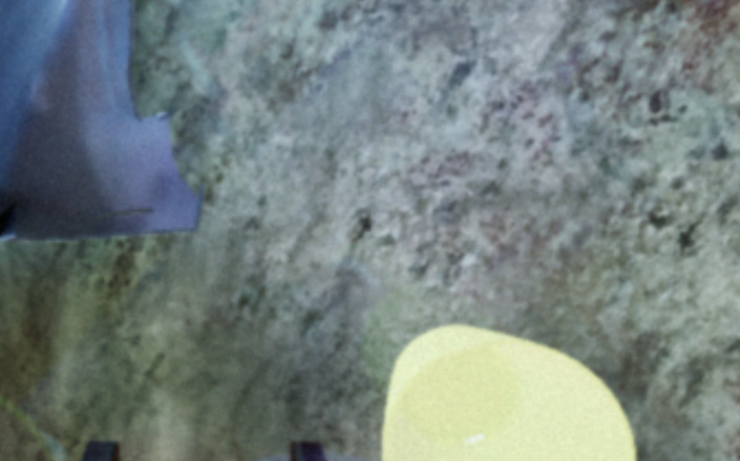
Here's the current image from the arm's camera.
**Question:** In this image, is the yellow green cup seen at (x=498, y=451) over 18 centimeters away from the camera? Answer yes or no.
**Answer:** yes

